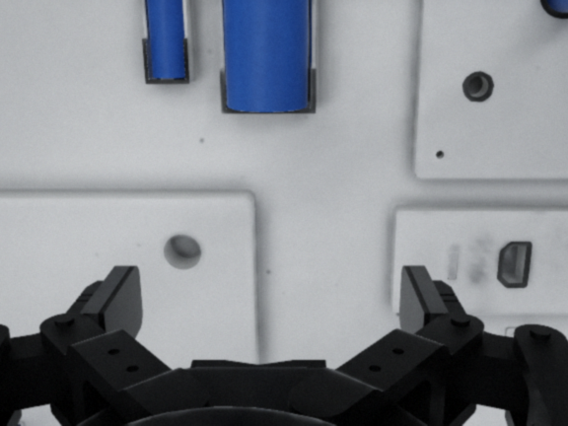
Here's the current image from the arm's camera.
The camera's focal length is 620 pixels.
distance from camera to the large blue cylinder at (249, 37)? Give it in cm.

roughly 23.2 cm

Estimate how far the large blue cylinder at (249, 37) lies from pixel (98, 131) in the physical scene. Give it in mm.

roughly 89 mm

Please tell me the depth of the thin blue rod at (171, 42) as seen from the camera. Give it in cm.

roughly 25.2 cm

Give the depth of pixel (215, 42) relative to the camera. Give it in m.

roughly 0.265 m

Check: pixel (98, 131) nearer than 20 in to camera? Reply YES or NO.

YES

